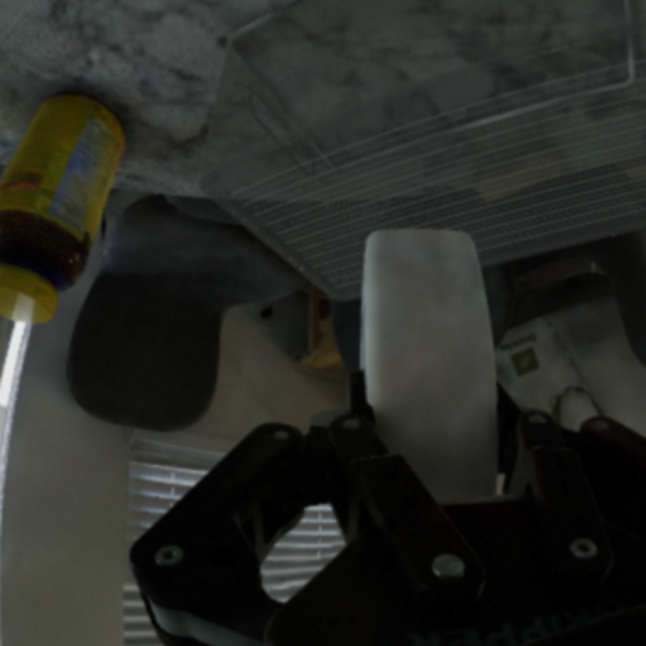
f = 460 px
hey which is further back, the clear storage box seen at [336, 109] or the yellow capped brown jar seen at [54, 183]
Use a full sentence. Given the clear storage box seen at [336, 109] and the yellow capped brown jar seen at [54, 183], the farther one from the lens is the yellow capped brown jar.
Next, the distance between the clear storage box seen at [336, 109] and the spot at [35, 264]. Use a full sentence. Between the clear storage box seen at [336, 109] and the spot at [35, 264], the distance is 19.5 cm.
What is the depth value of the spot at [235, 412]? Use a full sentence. The spot at [235, 412] has a depth from the camera of 149.5 cm.
